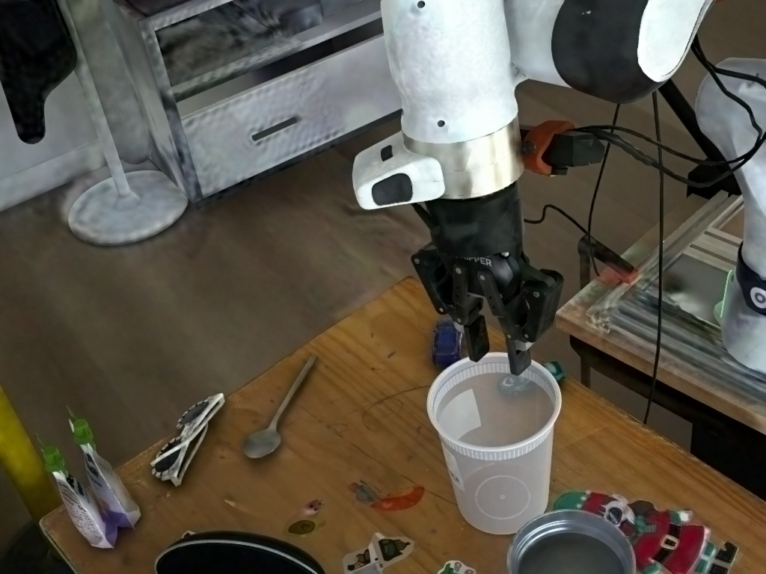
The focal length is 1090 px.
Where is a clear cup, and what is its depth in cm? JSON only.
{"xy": [499, 486], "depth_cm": 95.1}
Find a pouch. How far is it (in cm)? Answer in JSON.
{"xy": [80, 510], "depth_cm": 100.7}
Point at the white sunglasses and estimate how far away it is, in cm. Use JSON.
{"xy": [176, 445], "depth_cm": 109.9}
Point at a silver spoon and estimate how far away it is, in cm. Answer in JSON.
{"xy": [262, 445], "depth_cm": 112.5}
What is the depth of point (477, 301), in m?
0.918
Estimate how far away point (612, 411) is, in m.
1.105
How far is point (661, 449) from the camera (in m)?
1.060
